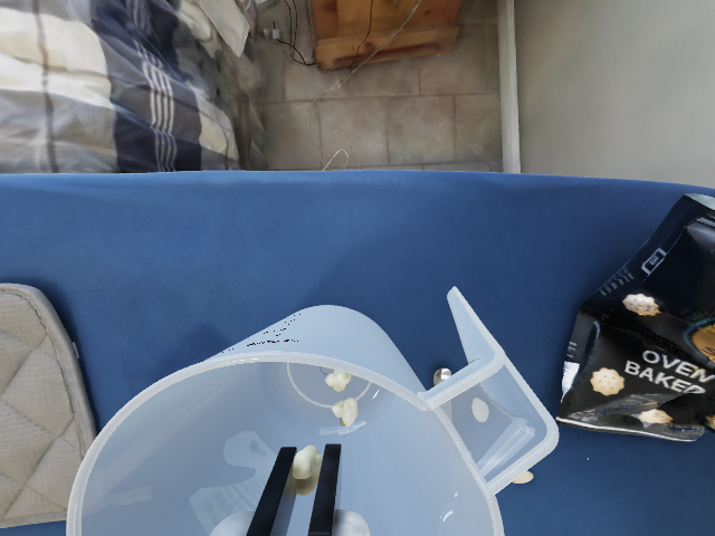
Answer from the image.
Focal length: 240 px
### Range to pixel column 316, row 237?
186 millimeters

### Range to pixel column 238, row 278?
189 millimeters

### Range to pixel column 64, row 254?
190 millimeters

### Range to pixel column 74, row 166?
395 millimeters

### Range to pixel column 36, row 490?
195 millimeters

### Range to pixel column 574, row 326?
183 millimeters

